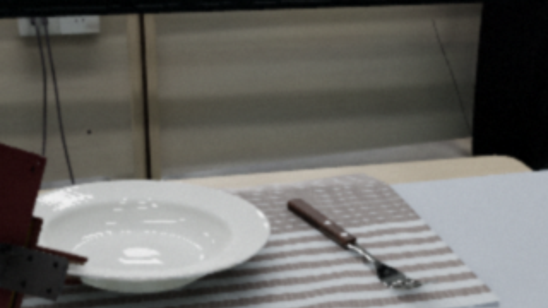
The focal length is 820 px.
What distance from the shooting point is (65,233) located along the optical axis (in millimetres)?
682

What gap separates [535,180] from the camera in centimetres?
87.2

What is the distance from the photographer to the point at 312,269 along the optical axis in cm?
67.8

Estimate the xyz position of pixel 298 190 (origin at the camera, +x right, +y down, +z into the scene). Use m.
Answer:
(0.025, 0.038, 0.829)

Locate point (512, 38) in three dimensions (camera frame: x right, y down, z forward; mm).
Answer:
(517, -249, 1796)

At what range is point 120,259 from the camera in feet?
2.135

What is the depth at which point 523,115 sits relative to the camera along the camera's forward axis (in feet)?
6.185

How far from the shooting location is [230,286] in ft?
2.131

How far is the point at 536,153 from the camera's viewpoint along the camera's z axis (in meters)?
1.865

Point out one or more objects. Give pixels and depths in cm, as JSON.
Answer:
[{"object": "fork", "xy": [391, 278], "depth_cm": 66.2}]

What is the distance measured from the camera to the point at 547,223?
0.774 metres
